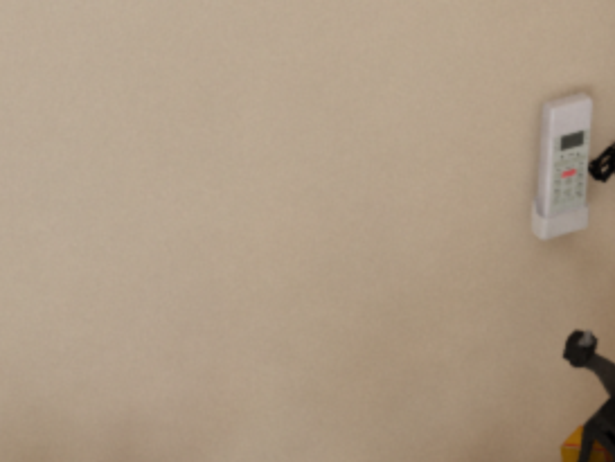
spatial distance the white remote at (571, 185) to the spot at (255, 370) (feet) ... 1.2
the white remote at (571, 185) camera depth (feet) ... 10.0
range to the spot at (116, 154) (feet) ... 9.1
the spot at (23, 104) depth estimate (feet) ... 8.9
straight-line distance the spot at (467, 125) to the spot at (61, 404) (feet) ... 1.6
